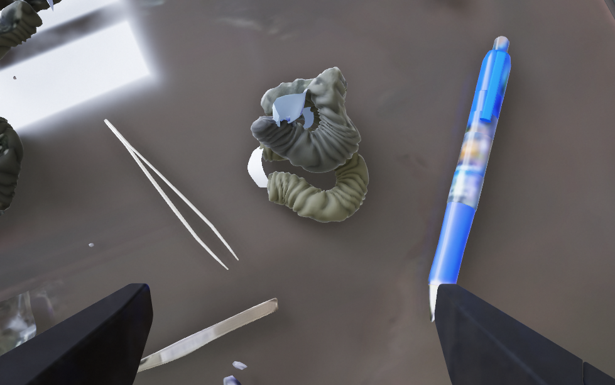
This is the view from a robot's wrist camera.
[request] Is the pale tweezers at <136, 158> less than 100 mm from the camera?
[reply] no
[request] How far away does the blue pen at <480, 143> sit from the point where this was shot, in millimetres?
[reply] The depth is 217 mm.
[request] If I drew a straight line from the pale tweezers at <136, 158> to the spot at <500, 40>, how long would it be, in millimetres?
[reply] Somewhere around 200 mm.
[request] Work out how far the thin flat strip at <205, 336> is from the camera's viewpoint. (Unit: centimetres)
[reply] Estimated at 20.8 cm.
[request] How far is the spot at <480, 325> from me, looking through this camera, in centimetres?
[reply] That's 8.0 cm.
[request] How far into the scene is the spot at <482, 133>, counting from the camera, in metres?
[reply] I'd estimate 0.218 m.
